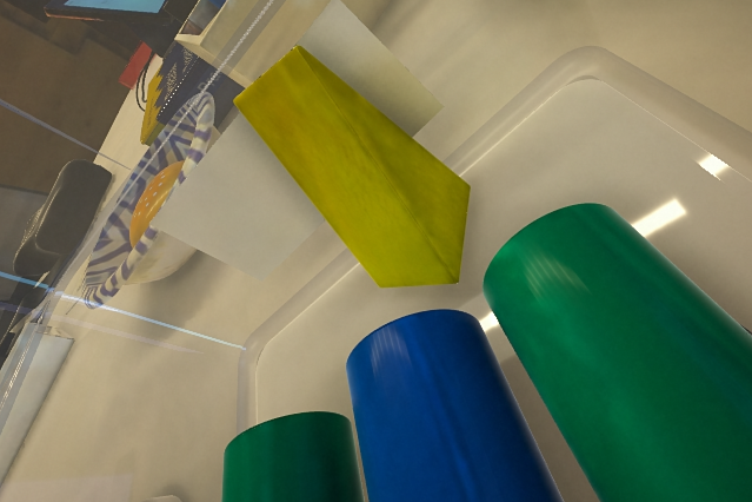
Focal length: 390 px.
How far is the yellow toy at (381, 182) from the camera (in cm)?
8.8
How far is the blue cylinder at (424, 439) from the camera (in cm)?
6.2
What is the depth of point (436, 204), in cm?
9.6
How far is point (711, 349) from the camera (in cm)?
4.5
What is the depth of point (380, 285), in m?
0.12
